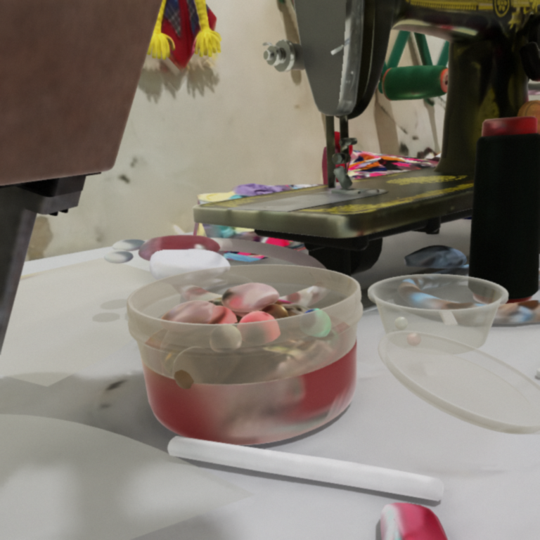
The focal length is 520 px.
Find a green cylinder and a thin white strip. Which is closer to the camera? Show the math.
Green cylinder: at (422, 84), depth ≈ 88.5 cm
Thin white strip: at (386, 483), depth ≈ 16.8 cm
Compare the depths: 16.8 < 88.5
Closer to the camera: thin white strip
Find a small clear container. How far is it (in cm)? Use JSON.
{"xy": [422, 322], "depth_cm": 26.3}
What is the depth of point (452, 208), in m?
0.365
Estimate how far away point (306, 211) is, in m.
0.341
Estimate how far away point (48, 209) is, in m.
0.169
